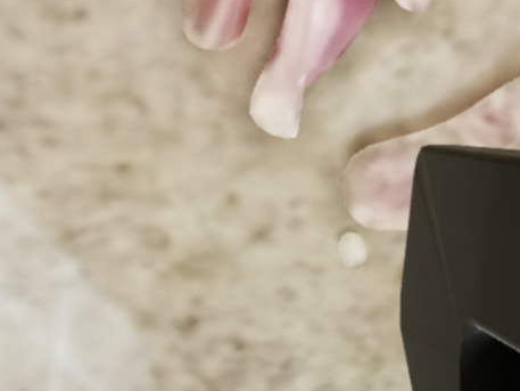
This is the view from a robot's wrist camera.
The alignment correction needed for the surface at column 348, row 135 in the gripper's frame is 3 centimeters to the right and 2 centimeters down.
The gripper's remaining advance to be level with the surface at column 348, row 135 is 7 centimeters.
